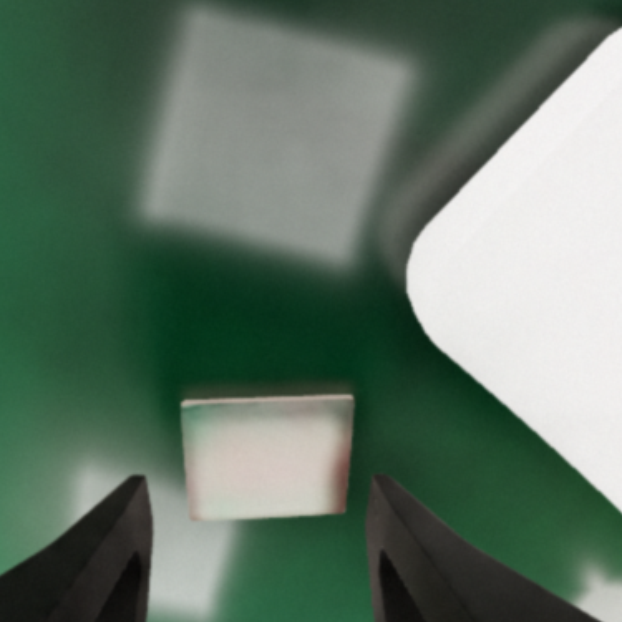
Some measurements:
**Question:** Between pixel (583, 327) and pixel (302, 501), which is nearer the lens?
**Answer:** Pixel (583, 327)

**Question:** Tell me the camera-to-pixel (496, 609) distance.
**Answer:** 60 mm

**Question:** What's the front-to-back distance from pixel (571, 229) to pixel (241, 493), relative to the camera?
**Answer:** 43 mm

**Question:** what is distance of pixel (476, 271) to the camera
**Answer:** 88 mm

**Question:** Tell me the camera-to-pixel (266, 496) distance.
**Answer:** 129 mm

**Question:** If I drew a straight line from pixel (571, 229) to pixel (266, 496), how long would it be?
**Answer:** 85 mm

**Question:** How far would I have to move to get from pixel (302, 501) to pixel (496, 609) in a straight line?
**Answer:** 75 mm

